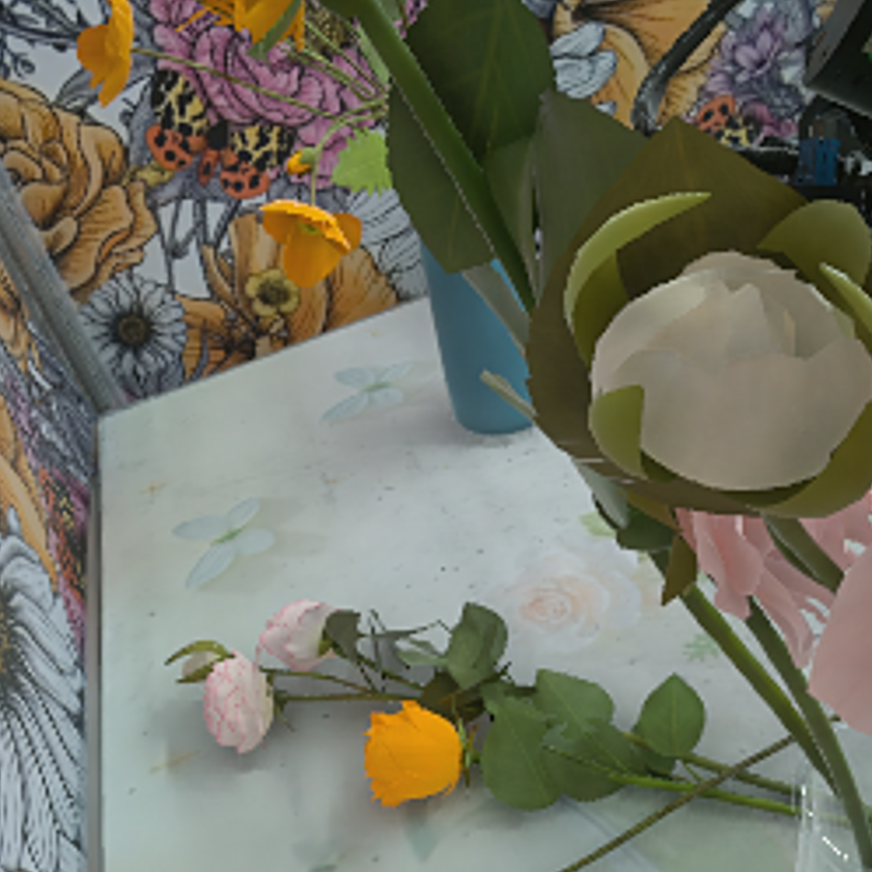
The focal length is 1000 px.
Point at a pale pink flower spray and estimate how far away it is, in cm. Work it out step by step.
Position in the image: (478, 628)
Edge pixels: (203, 684), (507, 646)
Apparent size = sqrt((507 - 203)**2 + (684 - 646)**2) = 306 px
Real size ~ 19.4 cm
Depth = focal length * real size / apparent size = 1000 * 19.4 / 306 = 63.4 cm
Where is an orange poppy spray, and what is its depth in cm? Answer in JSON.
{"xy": [320, 229], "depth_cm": 54.1}
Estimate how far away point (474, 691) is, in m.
0.590
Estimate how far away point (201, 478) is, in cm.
95.3
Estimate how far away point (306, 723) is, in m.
0.657
